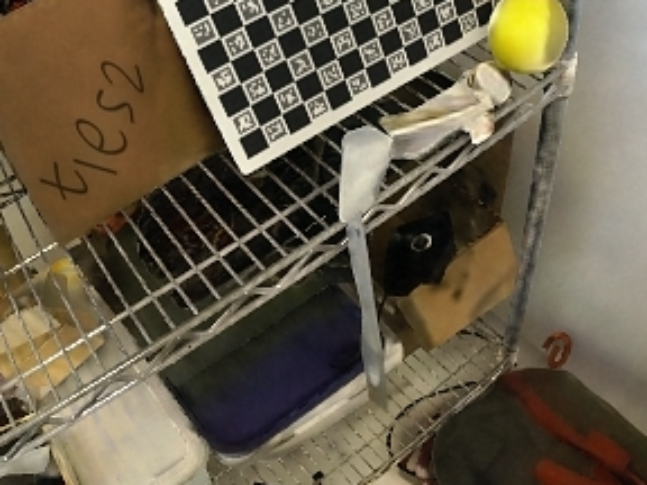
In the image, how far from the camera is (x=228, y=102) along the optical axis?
486mm

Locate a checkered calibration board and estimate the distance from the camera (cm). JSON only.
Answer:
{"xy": [320, 3], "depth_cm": 47.9}

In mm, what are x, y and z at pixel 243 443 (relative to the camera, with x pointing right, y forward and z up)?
(-102, 803, -258)

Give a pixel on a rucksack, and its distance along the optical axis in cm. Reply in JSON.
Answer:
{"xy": [504, 468], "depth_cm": 91.2}

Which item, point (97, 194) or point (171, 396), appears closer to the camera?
point (97, 194)

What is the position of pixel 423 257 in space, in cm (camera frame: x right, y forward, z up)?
(14.1, 91.7, -2.2)

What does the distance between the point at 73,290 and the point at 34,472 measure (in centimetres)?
35.3

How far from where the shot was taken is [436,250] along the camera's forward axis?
0.92 metres

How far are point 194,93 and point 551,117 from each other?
0.37 m

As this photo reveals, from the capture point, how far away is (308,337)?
885 mm

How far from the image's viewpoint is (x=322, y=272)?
90.3cm

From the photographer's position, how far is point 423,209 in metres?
1.15

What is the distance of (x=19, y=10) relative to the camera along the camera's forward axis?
15.02 inches

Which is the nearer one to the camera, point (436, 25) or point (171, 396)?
point (436, 25)

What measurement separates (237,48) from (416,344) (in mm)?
706

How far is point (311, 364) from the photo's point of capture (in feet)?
2.83

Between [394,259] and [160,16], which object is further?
[394,259]

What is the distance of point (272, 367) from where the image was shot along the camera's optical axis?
86.1 cm

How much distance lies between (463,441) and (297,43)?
27.62 inches
